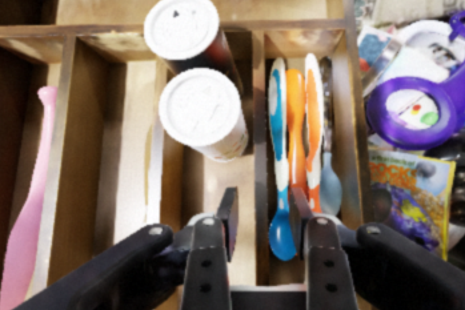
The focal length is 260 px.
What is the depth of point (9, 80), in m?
0.210
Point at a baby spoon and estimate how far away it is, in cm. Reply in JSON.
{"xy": [280, 249], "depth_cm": 19.1}
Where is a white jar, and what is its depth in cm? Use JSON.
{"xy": [212, 111], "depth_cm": 13.2}
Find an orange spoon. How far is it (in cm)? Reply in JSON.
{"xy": [313, 100], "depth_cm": 21.3}
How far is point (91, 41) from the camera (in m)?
0.200
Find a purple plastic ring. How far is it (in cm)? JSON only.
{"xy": [448, 108], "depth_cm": 55.5}
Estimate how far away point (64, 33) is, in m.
0.191
